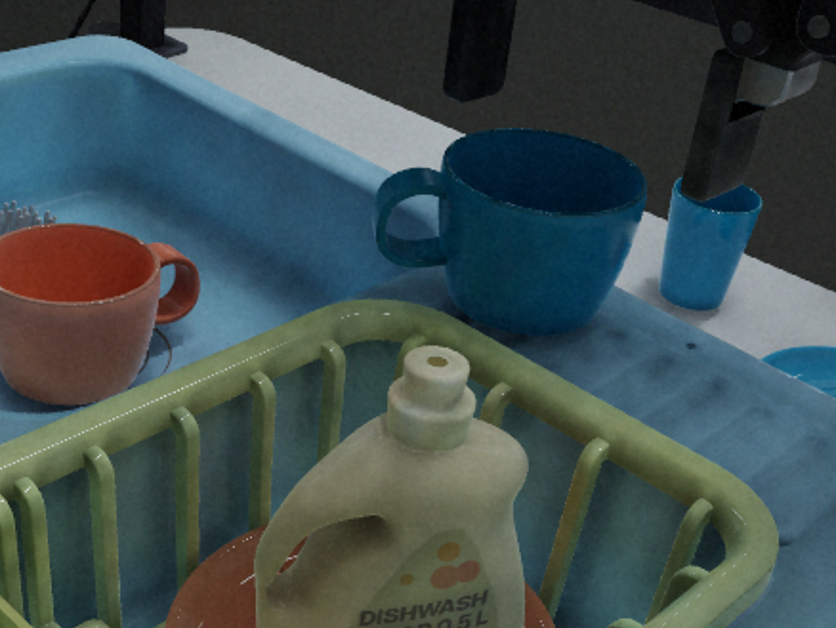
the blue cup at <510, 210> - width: 7 centimetres
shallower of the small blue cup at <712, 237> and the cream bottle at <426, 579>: the cream bottle
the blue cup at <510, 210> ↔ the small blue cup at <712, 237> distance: 27 centimetres
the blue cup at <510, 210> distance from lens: 33 centimetres
